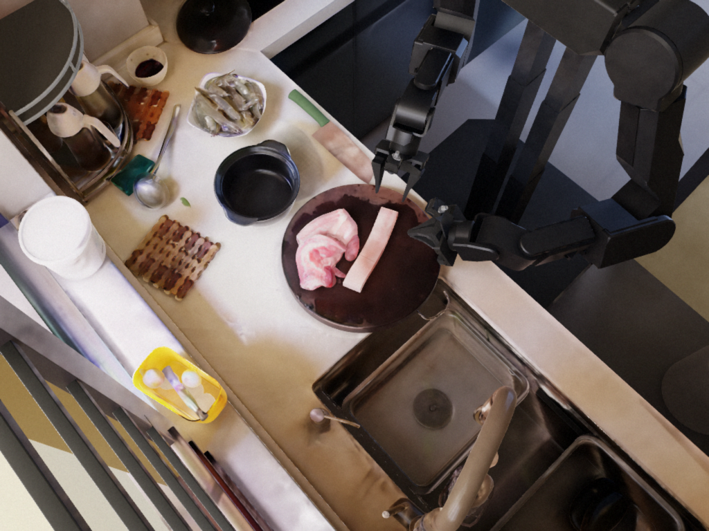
Operator: distance from the green handled kitchen knife near (345, 147) to the kitchen tap near (437, 520)? Measure in feet. Answer in JSON.
Robot: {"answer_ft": 3}
Operator: distance from pixel (623, 137) to the reddish-brown trivet near (149, 111)? Measure in feet. Answer in JSON.
Robot: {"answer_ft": 3}
Operator: distance from pixel (316, 262) to pixel (650, 225)? Measure in feet. Answer in JSON.
Robot: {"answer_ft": 2}
Operator: distance from pixel (292, 197) to the wooden trivet near (166, 245)? Measure in feet. Answer in JSON.
Robot: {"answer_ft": 1}
